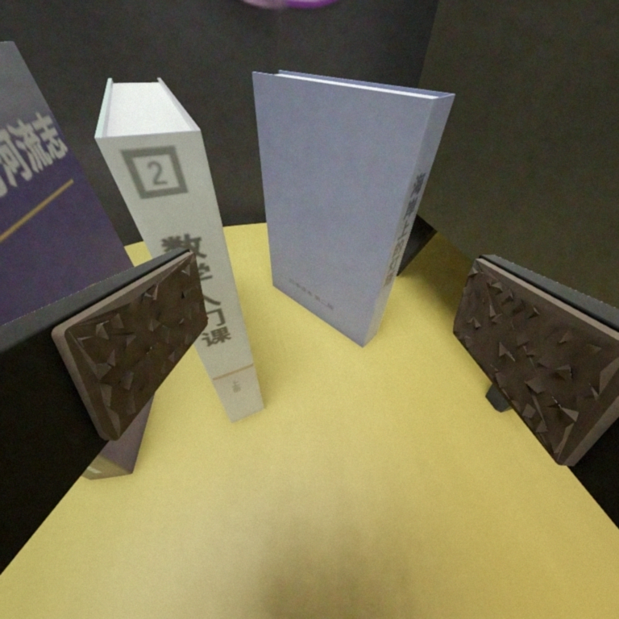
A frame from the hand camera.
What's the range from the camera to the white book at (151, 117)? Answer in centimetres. 13
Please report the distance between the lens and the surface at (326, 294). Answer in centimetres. 33
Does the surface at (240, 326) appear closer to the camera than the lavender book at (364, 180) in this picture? yep
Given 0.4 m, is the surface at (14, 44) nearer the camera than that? yep
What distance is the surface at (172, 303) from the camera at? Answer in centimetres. 7
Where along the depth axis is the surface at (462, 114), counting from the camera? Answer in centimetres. 26
